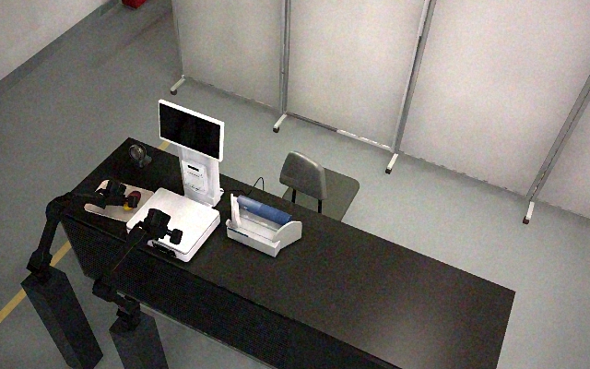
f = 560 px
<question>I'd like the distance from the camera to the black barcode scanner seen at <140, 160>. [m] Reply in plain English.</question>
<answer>The depth is 3.09 m.</answer>
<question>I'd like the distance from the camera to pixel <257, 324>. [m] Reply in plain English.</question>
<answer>The depth is 2.75 m.</answer>
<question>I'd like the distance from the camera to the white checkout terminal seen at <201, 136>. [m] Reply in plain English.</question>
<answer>The depth is 2.60 m.</answer>
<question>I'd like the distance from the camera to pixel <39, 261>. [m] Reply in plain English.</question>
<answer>The depth is 2.48 m.</answer>
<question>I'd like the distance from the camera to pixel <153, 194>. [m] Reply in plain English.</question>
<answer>The depth is 3.00 m.</answer>
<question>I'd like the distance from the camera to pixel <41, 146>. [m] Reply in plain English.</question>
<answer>The depth is 4.39 m.</answer>
